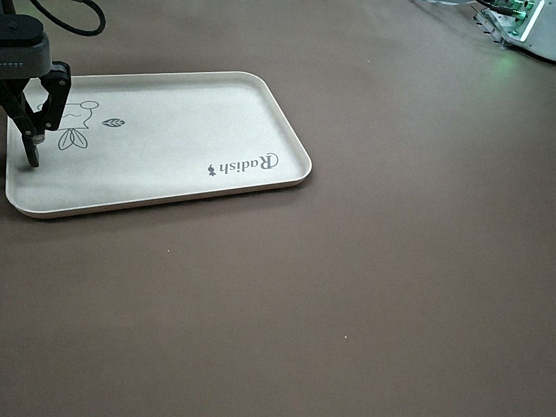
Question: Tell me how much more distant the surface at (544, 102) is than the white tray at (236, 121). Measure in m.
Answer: 0.20 metres

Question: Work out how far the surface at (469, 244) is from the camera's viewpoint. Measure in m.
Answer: 0.49 metres

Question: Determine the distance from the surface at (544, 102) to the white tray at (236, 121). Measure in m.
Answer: 0.54 metres

